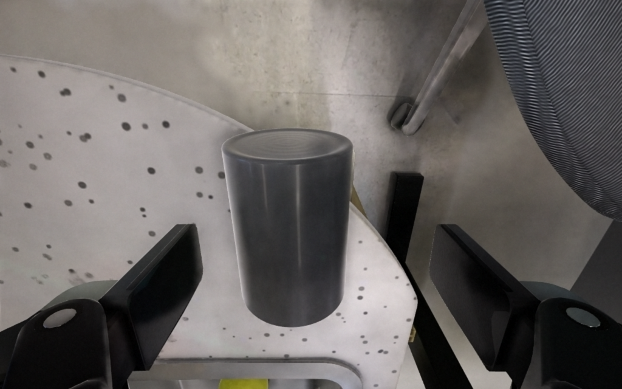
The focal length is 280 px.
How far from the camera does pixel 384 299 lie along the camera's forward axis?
152 mm

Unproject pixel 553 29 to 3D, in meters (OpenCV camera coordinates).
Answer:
(0.186, -0.127, 0.212)

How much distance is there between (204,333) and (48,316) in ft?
0.412

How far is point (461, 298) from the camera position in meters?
0.077

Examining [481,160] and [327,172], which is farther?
[481,160]

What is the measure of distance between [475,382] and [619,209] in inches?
46.38

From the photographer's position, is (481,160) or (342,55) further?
(481,160)

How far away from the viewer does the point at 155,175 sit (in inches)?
4.66

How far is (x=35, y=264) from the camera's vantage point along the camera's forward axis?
136mm

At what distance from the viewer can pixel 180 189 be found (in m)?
0.121

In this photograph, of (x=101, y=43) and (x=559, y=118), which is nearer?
(x=559, y=118)

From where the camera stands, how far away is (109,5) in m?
0.561

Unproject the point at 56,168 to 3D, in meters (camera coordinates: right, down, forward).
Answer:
(-0.107, -0.011, 0.116)

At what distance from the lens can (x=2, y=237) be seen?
0.425 feet

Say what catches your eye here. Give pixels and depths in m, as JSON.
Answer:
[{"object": "grey cylinder", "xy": [283, 168], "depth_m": 0.073}]

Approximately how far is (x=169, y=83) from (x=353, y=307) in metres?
0.662

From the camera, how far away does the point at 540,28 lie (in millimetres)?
215

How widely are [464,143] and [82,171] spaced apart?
0.770 m
